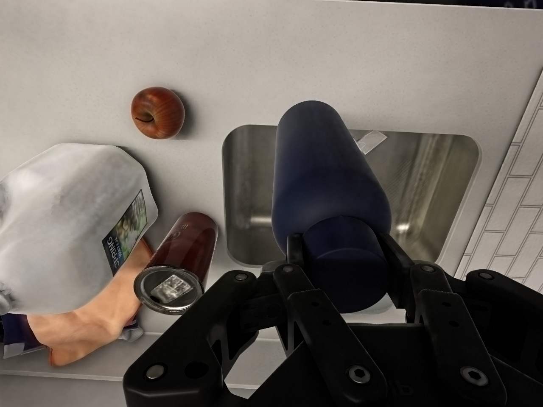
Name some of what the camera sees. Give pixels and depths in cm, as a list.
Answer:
- white plastic gallon jug [68, 205]: 32.1 cm
- dark red tumbler [196, 255]: 42.0 cm
- red apple [150, 104]: 36.4 cm

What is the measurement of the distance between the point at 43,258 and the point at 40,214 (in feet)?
0.142

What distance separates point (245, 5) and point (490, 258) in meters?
0.551

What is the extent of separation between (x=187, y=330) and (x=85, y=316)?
1.819 feet

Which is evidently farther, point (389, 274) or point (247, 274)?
point (389, 274)

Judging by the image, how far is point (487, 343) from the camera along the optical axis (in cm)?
11.2

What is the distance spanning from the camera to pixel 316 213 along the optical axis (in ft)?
0.528

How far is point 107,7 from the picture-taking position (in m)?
0.367

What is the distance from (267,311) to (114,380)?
2.078 feet

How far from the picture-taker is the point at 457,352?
74 mm

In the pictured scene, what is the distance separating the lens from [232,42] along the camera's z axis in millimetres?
381

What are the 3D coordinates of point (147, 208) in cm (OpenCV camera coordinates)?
(-18.6, 0.8, 46.3)

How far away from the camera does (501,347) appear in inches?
4.33

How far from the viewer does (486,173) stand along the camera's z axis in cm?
45.8

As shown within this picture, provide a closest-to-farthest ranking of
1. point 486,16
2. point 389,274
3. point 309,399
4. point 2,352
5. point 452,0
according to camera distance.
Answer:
point 309,399, point 389,274, point 486,16, point 2,352, point 452,0

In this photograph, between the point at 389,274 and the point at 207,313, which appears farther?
the point at 389,274

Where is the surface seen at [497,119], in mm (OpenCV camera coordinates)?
(306, -114, 418)

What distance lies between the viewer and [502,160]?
17.61 inches
